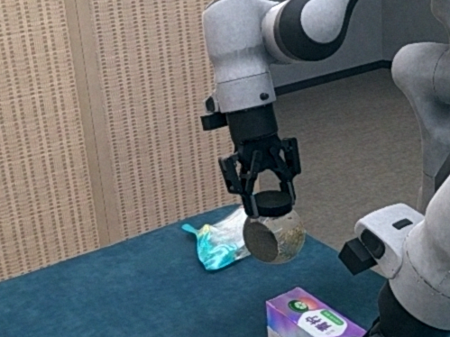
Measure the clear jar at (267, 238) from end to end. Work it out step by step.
Actual size ≈ 9.5 cm
Opposite edges: (244, 242), (304, 234)
Size in pixels = √((304 - 244)² + (242 - 234)²) = 61 px
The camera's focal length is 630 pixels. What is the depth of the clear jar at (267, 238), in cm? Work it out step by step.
Distance = focal length · actual size / size in pixels = 630 · 9.5 / 61 = 98.1 cm
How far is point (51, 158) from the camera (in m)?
1.691
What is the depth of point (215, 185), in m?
1.926
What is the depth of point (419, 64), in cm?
118.2
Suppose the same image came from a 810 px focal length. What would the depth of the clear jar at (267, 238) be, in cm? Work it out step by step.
Distance = focal length · actual size / size in pixels = 810 · 9.5 / 61 = 126.1 cm
